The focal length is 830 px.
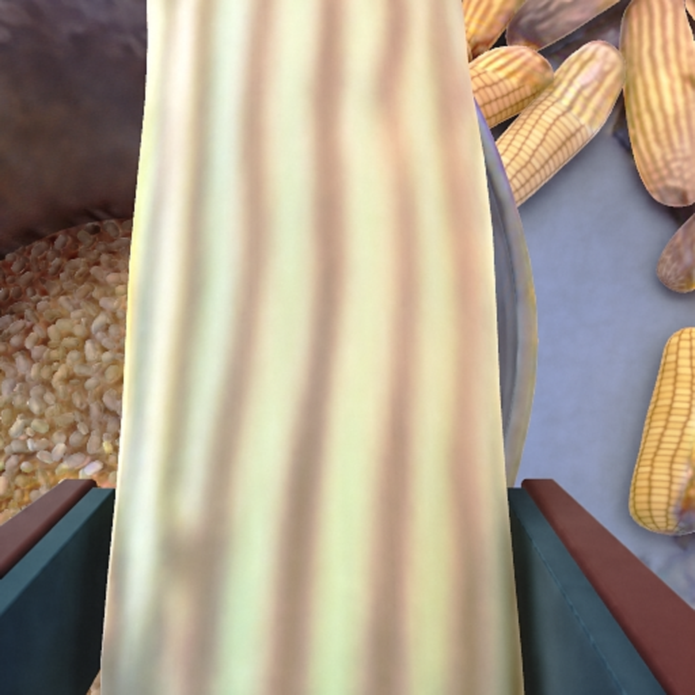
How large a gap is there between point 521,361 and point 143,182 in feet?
0.379

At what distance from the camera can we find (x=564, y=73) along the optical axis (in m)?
0.583

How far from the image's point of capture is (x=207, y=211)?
96 millimetres

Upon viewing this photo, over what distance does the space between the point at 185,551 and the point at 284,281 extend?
0.099ft

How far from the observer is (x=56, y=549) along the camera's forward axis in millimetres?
85

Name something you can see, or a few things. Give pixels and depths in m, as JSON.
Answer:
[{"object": "ear", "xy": [532, 164], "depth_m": 0.561}]

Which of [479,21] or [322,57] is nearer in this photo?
[322,57]

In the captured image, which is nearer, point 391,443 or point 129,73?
point 391,443

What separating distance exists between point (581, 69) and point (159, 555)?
0.569 m

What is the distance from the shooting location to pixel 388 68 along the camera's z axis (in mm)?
102

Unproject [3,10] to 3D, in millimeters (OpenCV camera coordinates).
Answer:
(-128, -125, 307)

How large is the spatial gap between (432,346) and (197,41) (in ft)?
0.166

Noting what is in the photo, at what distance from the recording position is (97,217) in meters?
0.456

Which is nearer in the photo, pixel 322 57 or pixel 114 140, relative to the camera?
pixel 322 57

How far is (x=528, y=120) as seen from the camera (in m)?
0.572

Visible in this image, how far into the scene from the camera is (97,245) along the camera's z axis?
1.473ft

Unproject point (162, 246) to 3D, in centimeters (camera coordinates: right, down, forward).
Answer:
(-2.2, -1.2, 9.9)

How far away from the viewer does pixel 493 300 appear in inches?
4.03
